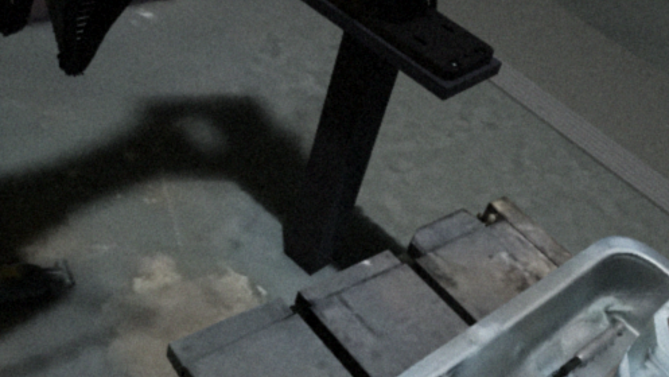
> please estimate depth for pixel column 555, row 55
144.6 centimeters
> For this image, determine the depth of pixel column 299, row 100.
119.1 centimeters
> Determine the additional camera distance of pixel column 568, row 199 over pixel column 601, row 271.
63.9 centimeters
